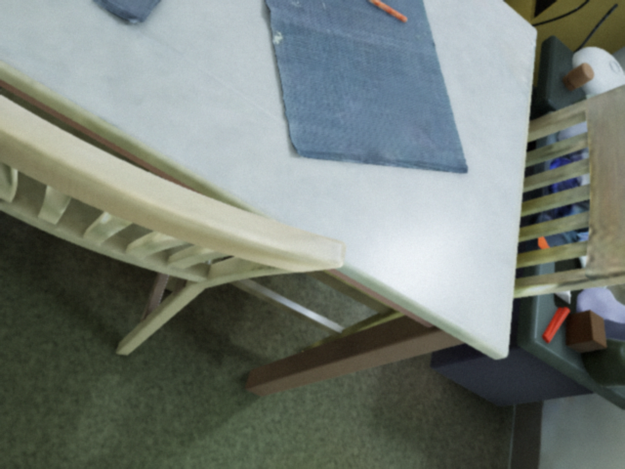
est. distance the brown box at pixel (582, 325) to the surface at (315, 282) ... 69 cm
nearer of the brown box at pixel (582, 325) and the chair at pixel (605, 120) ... the chair
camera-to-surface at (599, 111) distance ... 109 cm
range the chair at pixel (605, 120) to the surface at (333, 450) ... 99 cm
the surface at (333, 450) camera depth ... 147 cm
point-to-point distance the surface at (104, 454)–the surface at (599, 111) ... 119 cm
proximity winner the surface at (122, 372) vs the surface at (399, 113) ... the surface at (399, 113)
